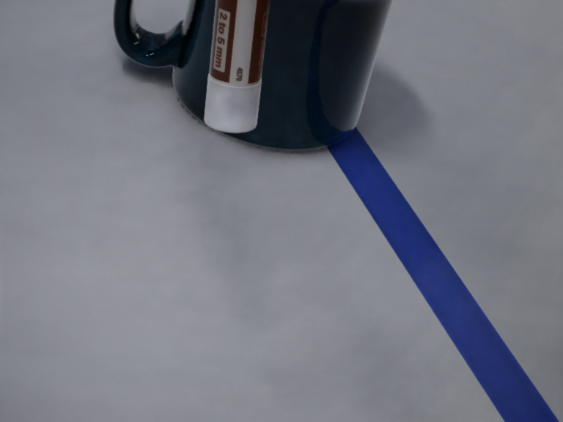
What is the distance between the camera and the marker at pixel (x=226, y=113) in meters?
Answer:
0.459 m
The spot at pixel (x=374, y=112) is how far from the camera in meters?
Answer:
0.729 m
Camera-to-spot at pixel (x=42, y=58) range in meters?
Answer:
0.696 m
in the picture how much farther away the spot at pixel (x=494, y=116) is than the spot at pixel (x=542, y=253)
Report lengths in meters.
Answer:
0.103 m
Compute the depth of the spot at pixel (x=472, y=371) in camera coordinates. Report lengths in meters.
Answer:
0.568 m
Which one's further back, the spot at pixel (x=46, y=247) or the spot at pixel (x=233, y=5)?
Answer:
the spot at pixel (x=46, y=247)
